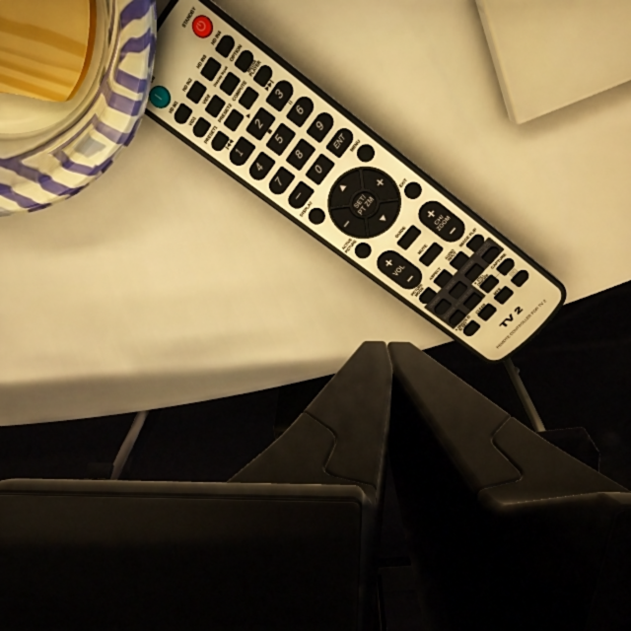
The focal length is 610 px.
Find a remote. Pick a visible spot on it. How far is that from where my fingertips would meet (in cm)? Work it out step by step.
Where the fingertips would meet: pixel (383, 368), depth ≈ 11.2 cm
Remote: pixel (382, 225), depth ≈ 25.6 cm
Ahead = object depth - fingertip depth = 25.6 - 11.2 = 14.4 cm
Right of the fingertips ≈ 1.5 cm
Down from the fingertips ≈ -4.8 cm
Straight-line distance = √(ahead² + right² + down²) = √(14.4² + 1.5² + (-4.8)²) = 15.3 cm
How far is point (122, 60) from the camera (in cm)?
21.7
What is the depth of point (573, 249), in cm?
28.2
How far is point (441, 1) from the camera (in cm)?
24.0
